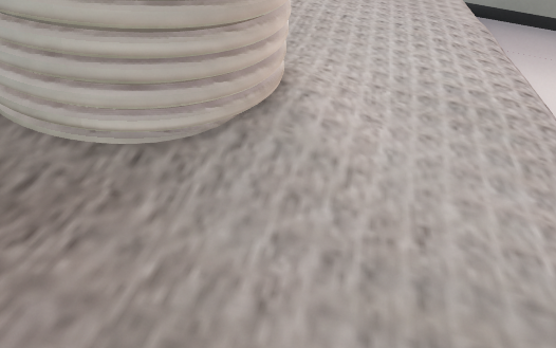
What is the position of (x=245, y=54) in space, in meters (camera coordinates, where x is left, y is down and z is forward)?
(0.007, -0.024, 0.076)

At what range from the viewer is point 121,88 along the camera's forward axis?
0.068m

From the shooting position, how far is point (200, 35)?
2.66 inches

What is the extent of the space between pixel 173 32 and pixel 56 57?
0.020 meters

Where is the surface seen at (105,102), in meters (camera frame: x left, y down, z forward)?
(0.031, -0.013, 0.068)

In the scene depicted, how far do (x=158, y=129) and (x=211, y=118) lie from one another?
1.1 cm

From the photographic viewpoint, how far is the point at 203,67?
70mm

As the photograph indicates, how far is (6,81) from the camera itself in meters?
0.068

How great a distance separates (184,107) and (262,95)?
0.065 feet

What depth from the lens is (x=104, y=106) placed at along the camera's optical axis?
0.068 m

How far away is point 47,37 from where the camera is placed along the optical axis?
0.061 m

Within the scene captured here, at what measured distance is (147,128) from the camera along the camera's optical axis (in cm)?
7.3

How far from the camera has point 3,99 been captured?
7.2 centimetres

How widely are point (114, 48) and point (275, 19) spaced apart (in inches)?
1.35

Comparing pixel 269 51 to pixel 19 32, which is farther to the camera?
pixel 269 51

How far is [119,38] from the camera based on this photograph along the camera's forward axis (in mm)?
63

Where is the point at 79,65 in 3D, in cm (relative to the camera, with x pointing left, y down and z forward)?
(3.4, -1.9, 6.4)

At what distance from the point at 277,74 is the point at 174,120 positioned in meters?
0.032
